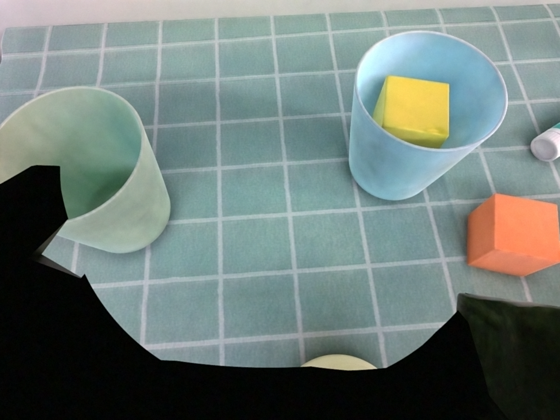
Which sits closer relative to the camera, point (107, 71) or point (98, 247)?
point (98, 247)

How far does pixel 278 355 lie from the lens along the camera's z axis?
8.65 inches

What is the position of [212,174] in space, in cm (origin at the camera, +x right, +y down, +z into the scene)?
(-4.8, -2.5, 26.6)

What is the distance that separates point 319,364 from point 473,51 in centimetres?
18.2

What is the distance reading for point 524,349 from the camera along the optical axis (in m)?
0.074

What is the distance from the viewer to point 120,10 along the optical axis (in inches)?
12.32

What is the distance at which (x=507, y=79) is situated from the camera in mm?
294

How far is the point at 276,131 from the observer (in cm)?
27.9

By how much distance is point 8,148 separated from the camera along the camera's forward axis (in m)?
0.189

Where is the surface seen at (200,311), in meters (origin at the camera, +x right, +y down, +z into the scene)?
(-0.049, 0.062, 0.230)

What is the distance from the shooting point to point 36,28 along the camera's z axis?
0.321 meters

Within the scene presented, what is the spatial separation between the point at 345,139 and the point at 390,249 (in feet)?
0.286

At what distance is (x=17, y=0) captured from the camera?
300 millimetres

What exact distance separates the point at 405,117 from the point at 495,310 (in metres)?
0.132

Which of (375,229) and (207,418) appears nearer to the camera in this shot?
(207,418)

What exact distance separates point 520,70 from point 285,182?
0.211 meters

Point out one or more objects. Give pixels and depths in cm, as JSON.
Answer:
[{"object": "light blue cup", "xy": [483, 94], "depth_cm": 20.3}, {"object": "orange block", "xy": [512, 221], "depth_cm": 21.2}]

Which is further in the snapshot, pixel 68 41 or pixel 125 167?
pixel 68 41
